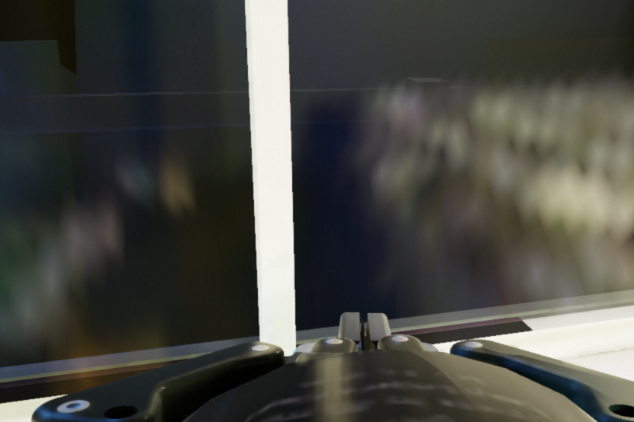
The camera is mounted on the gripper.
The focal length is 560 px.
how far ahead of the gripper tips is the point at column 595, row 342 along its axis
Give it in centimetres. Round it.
8
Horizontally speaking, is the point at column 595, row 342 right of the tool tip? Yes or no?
Yes
